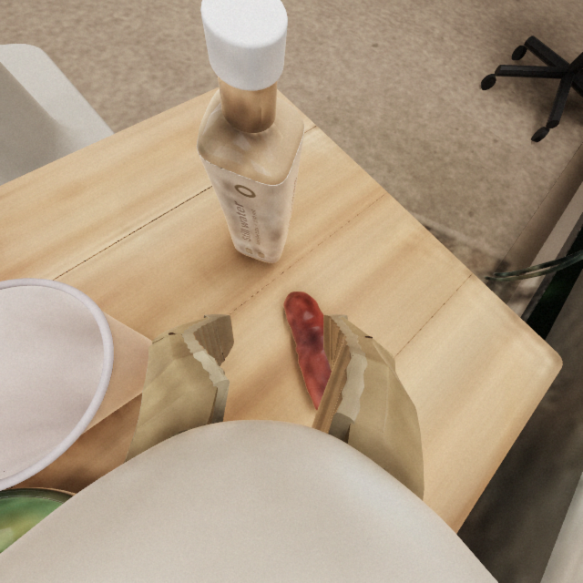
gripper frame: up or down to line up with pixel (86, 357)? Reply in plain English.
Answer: To aim directly at pixel (86, 357), the end effector must shift, in its own frame, down.
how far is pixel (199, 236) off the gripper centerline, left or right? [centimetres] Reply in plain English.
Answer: I need to move sideways to line up with pixel (199, 236), and the move is 10.7 centimetres to the left.
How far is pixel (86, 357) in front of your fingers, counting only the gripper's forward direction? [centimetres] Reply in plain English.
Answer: To be level with pixel (86, 357), the gripper must still advance 3.2 centimetres.
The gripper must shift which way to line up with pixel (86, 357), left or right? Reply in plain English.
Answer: Relative to the end effector, pixel (86, 357) falls on the left.
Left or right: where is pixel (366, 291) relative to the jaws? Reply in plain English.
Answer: From the hand's current position, pixel (366, 291) is to the right.
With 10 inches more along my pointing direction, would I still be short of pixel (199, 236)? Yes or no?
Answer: No.
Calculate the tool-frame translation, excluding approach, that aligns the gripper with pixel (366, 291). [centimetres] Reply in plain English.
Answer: The in-plane displacement from the gripper axis to pixel (366, 291) amounts to 9.9 centimetres to the right and 1.9 centimetres down.
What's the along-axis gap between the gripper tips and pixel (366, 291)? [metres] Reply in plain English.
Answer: Projected onto the approach axis, the distance from the fingertips to pixel (366, 291) comes to 0.121 metres.
